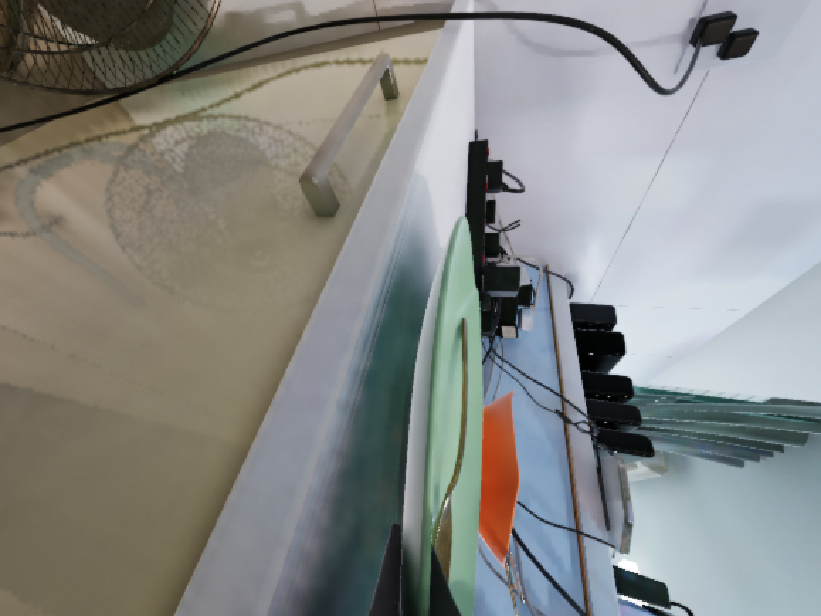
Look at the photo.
Distance from the fingertips to the spoon at (x=445, y=540): 6.2 cm.
